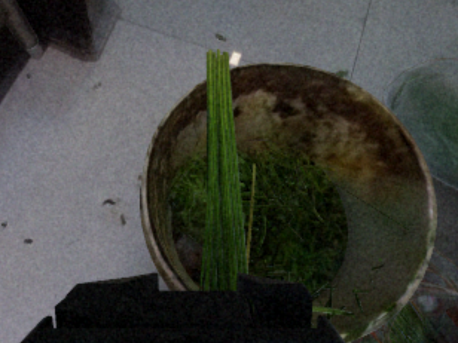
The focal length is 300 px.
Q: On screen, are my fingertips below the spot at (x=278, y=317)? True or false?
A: False
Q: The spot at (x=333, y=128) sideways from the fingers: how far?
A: Right 0.176 m
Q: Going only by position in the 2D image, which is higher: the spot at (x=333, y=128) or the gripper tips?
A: The spot at (x=333, y=128)
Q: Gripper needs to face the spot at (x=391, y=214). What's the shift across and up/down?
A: Right 0.225 m; up 0.002 m
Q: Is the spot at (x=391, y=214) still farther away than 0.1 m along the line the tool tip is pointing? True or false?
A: True
